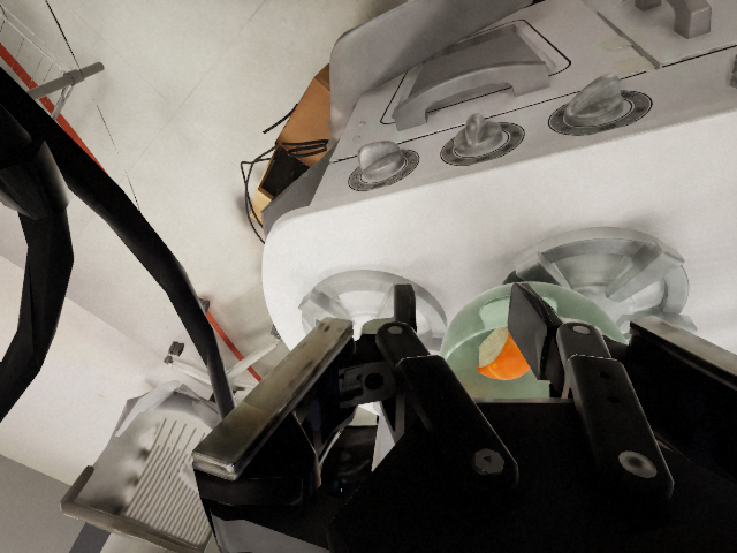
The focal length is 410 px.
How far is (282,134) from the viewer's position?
30.48 inches

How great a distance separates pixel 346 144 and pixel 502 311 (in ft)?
0.772

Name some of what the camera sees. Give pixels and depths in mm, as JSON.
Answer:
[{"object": "oven knob", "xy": [606, 105], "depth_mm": 254}]

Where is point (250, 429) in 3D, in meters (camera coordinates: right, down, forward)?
(-0.024, 0.031, 0.082)

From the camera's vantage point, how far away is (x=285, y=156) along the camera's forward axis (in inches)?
36.35

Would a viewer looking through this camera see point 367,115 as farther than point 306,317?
Yes

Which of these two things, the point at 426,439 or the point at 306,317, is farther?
the point at 306,317

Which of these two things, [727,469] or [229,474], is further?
[727,469]

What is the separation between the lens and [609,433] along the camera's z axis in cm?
7.8

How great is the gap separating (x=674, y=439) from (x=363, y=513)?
0.093m

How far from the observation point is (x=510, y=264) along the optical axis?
0.297 meters

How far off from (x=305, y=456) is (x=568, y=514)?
0.048 m

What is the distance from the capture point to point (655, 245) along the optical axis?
251 millimetres

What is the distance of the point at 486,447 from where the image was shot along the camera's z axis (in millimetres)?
76

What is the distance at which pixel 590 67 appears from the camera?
31.9 cm

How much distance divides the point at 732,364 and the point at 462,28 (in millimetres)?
413

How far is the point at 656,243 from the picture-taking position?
0.823 feet

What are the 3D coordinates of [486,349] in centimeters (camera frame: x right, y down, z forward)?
(8.5, 5.3, 29.6)
